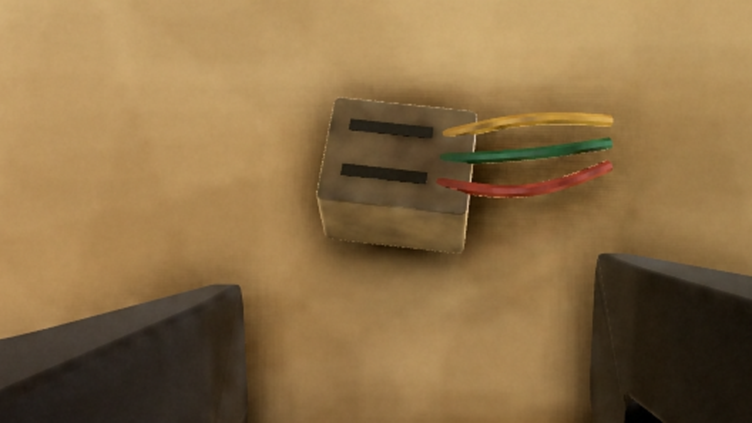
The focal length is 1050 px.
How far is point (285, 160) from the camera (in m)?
0.11
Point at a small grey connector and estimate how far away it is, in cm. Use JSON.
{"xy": [369, 161], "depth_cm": 9.8}
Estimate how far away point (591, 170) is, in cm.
9.9
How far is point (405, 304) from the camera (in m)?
0.10
